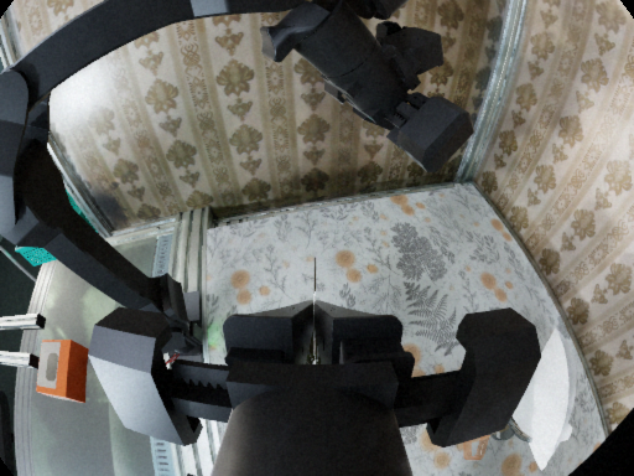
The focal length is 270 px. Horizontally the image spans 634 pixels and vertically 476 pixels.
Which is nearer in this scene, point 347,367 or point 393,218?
point 347,367

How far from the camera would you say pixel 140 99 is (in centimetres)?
36.7

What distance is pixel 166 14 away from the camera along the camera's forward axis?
9.8 centimetres

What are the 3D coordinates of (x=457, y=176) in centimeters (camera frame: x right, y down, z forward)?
(42.5, -18.5, 71.2)

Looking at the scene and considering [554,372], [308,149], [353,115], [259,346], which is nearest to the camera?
[259,346]

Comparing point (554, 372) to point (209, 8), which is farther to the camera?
point (554, 372)

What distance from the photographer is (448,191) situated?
62.6 centimetres

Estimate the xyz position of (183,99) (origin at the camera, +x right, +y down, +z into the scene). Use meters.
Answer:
(-0.243, -0.253, 0.398)

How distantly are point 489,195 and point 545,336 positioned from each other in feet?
1.372

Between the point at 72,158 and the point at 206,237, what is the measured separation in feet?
1.222

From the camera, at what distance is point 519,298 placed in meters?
0.429

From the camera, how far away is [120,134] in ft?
1.313

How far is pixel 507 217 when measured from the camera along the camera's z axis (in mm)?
586

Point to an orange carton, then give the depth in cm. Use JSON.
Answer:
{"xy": [67, 373], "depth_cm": 27.9}

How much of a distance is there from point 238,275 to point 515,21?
2.637 feet

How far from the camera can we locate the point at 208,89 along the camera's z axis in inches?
15.72

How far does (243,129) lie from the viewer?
481 mm

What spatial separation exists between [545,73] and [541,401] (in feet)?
1.975
